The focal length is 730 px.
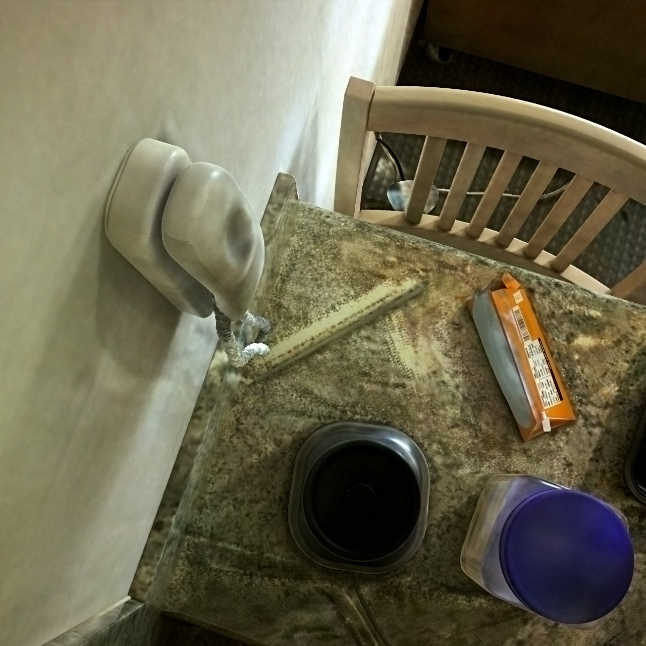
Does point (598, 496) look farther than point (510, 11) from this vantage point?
No

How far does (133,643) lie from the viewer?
2.329 ft

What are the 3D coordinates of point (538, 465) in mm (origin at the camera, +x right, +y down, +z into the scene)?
(242, 160, 824)

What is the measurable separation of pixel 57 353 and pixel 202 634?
2.076ft

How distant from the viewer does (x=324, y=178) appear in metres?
1.142

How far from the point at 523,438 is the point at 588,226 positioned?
1.048 ft

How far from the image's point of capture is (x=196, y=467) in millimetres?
746

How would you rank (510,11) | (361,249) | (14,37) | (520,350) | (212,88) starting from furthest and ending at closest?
(510,11), (361,249), (520,350), (212,88), (14,37)

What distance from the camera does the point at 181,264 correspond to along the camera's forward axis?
1.343 ft

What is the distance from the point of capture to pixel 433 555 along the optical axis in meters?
0.807

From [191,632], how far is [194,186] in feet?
2.278

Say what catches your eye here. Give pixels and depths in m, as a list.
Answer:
- wooden chair [595,150]: 0.829 m
- telephone handset [215,216]: 0.393 m
- orange food package [509,326]: 0.810 m

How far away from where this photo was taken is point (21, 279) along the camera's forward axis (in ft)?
1.071

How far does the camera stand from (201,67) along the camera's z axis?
1.527 feet

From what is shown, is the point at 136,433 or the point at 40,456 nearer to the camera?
the point at 40,456

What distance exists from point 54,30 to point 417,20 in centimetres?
177.9

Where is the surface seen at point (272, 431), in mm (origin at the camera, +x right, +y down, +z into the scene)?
(-58, 125, 838)

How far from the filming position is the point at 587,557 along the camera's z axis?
2.091 ft
